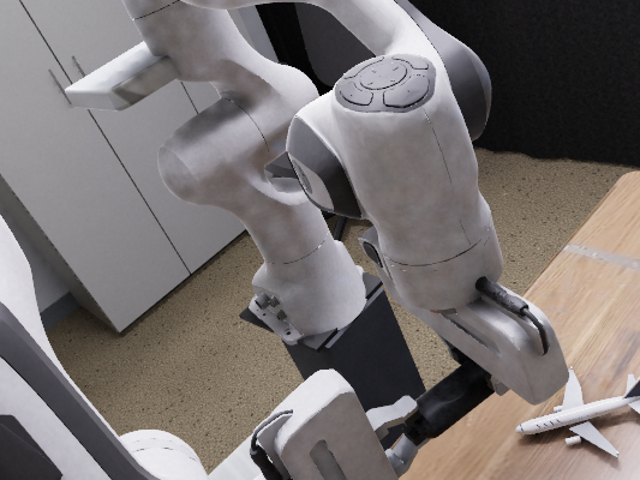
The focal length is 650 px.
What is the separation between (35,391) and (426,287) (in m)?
0.27

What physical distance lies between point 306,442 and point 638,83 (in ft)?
7.05

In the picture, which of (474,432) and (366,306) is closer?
(474,432)

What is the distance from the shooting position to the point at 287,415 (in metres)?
0.49

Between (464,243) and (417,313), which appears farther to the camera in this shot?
(417,313)

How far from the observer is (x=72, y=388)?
15.37 inches

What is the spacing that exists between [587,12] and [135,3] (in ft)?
6.15

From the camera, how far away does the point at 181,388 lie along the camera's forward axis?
2.42 m

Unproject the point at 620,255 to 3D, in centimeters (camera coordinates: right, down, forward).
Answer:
(42.9, 2.1, 92.7)

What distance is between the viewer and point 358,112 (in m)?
0.42

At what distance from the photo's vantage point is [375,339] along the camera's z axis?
3.518ft

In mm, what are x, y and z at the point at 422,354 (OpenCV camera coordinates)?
(330, 371, 2107)

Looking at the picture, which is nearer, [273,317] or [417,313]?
[417,313]

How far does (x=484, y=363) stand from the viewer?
20.35 inches

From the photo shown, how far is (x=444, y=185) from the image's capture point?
43.3 cm

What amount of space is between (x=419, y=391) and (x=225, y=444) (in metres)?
1.12

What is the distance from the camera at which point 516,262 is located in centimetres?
228.8
